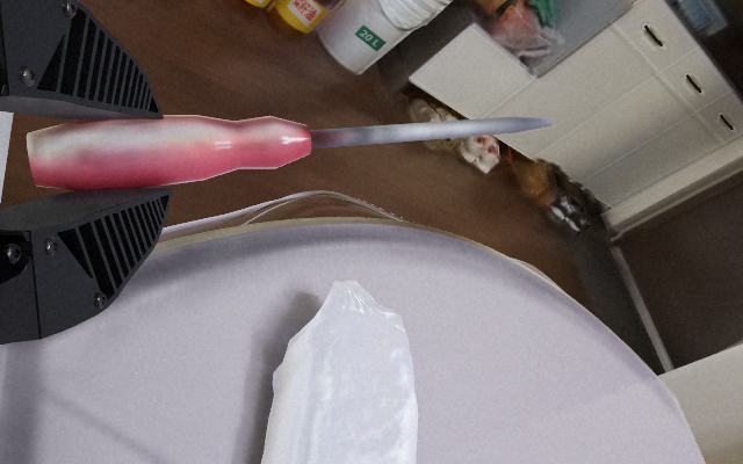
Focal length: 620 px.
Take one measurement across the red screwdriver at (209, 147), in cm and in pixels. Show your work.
Physical span: about 16.6 cm
Endpoints: (29, 159), (538, 128)
Apparent span = sqrt((538 - 29)^2 + (159 - 128)^2) = 510 px
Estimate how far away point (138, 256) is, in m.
0.162
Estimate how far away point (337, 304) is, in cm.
31.6
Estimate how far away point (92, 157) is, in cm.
16.6
